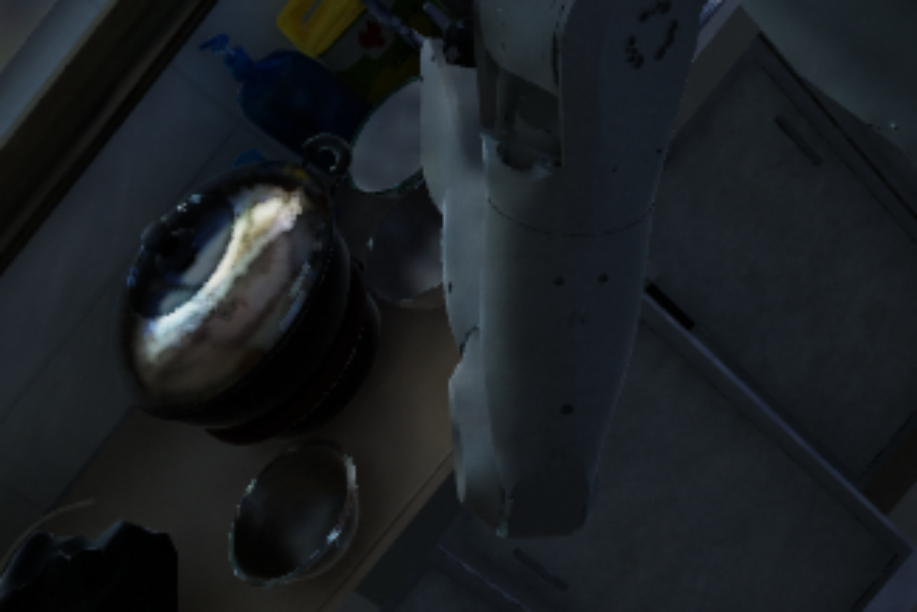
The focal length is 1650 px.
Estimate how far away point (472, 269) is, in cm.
138.8
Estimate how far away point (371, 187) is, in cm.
210.1
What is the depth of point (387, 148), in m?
2.149
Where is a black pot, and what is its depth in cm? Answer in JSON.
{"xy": [331, 334], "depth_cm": 188.9}
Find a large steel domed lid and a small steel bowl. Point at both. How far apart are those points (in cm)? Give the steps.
Large steel domed lid: pixel (229, 291), depth ≈ 184.0 cm
Small steel bowl: pixel (320, 506), depth ≈ 191.7 cm
Difference across the image ≈ 26.8 cm
Depth difference = 191.7 - 184.0 = 7.7 cm
Straight-line distance = √(difference across the image² + depth difference²) = √(26.8² + 7.7²) = 27.9 cm
